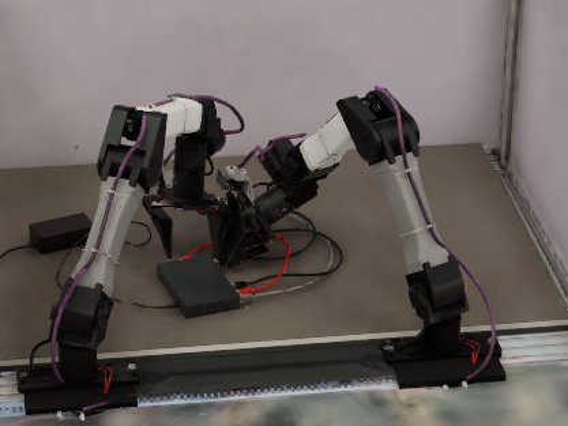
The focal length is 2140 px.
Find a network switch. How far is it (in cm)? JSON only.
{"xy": [198, 294], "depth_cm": 371.6}
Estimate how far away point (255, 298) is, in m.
3.737
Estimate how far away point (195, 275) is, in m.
3.775
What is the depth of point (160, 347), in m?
3.607
